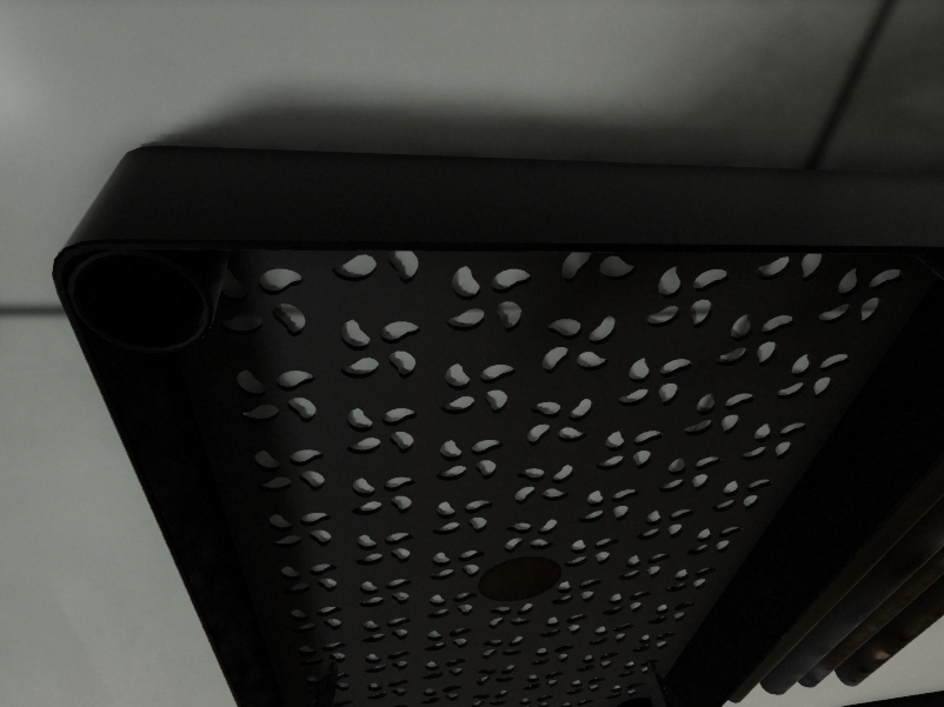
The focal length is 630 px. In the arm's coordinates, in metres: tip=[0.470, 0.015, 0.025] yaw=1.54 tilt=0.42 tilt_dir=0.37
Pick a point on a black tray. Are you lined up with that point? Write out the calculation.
Black tray: at (107, 277)
Where the gripper would land: (449, 391)
Offset right in the image: about -0.061 m
Offset up in the image: about 0.063 m
Image right, in the arm's axes = (cos(yaw), sin(yaw)) = (cos(1.54), sin(1.54)) = (0.031, 1.000)
Image up, in the arm's axes = (-sin(yaw), cos(yaw)) = (-1.000, 0.031)
Move = offset right * image right + offset up * image up = -0.061 * (0.031, 1.000) + 0.063 * (-1.000, 0.031) = (-0.065, -0.059) m
New position = tip + move = (0.470, 0.015) + (-0.065, -0.059) = (0.405, -0.044) m
Length of the move = sqrt((-0.065)^2 + (-0.059)^2) = 0.088 m
Lined up (within 0.02 m)? 0.088 >= 0.02, so no
